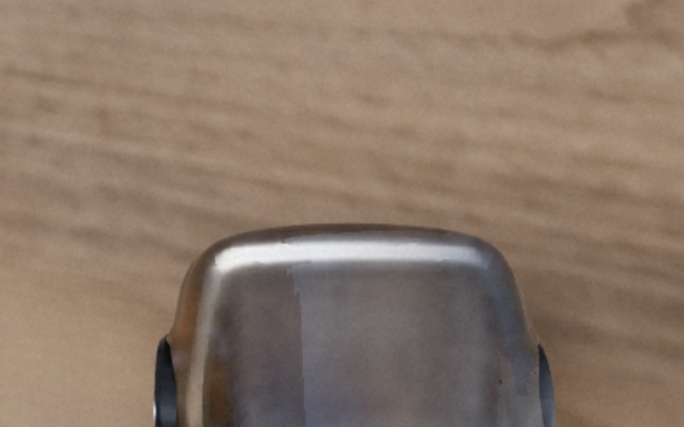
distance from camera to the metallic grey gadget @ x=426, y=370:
9.8 centimetres.
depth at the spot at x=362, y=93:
17.7 centimetres.
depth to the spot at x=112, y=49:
17.7 centimetres.
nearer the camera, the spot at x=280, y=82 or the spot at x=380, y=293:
The spot at x=380, y=293.
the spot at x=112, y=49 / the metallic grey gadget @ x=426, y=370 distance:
10.1 centimetres.
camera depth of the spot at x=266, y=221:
16.8 centimetres.
